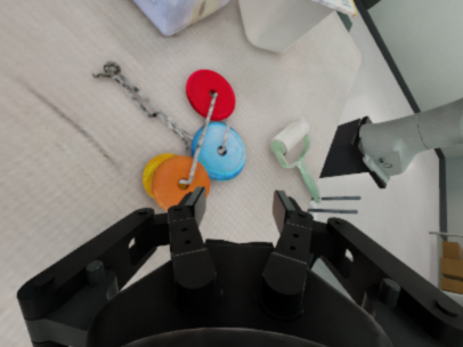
In the pointing direction, the distance still to close between the jaws and the blue disc at (208, 150) is 17.5 cm.
In the pointing direction, the distance still to close between the jaws and the yellow disc at (162, 156) is 12.9 cm.
In the pointing direction, the distance still to close between the jaws and the red disc at (202, 78) is 22.5 cm.
In the pointing direction, the distance still to close between the jaws and the lint roller at (278, 145) is 25.2 cm.
In the pointing direction, the distance still to close between the jaws and point (179, 199) is 10.6 cm.
In the pointing direction, the distance still to close between the jaws and point (267, 17) is 29.6 cm.
